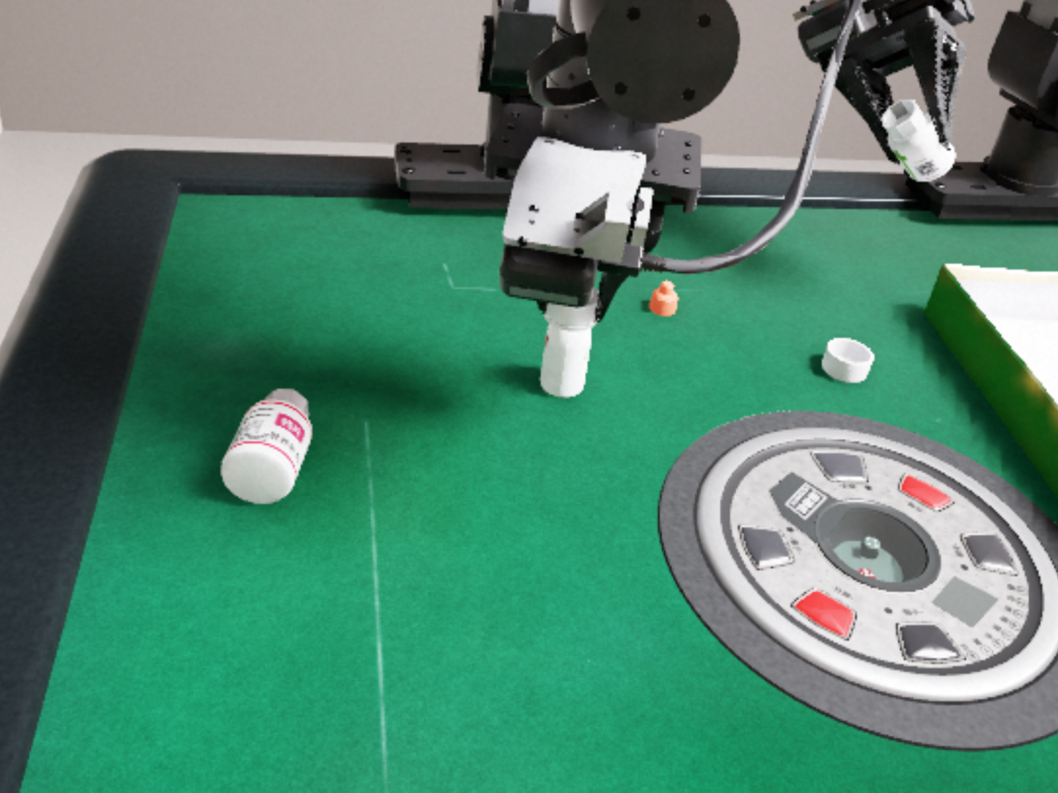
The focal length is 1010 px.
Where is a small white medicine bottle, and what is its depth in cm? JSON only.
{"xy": [260, 477], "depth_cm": 49.5}
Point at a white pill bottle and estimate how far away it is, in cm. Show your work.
Position in the image: (930, 165)
Endpoints: (890, 105), (942, 175)
Apparent size = sqrt((942 - 890)^2 + (175 - 105)^2) = 87 px
True size: about 6.0 cm
Depth = focal length * true size / apparent size = 1010 * 6.0 / 87 = 69.7 cm
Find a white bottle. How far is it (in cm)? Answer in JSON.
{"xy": [557, 375], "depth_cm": 60.2}
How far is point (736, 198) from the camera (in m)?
0.867
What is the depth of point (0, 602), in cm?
42.7
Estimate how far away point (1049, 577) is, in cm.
52.7
